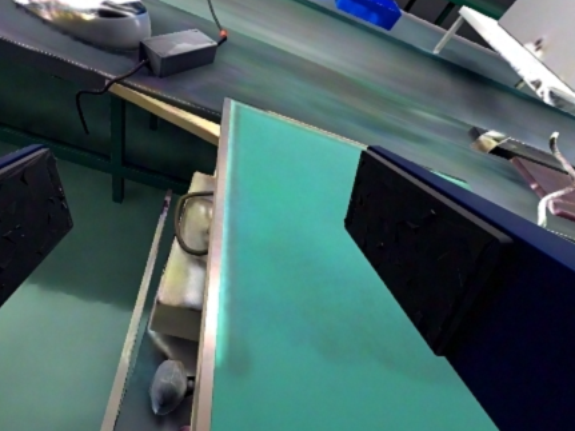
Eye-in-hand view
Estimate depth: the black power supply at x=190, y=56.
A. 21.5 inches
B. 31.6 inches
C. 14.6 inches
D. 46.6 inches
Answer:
A
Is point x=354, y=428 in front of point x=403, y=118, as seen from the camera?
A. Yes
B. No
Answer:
A
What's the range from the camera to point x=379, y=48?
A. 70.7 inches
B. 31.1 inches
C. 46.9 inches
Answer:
C
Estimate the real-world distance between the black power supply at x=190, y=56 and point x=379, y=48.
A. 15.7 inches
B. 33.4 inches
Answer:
B
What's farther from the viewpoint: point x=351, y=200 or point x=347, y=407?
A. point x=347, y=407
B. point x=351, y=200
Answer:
A
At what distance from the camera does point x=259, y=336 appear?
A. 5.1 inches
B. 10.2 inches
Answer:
B
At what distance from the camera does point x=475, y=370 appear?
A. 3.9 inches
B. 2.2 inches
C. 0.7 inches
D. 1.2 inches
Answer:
B
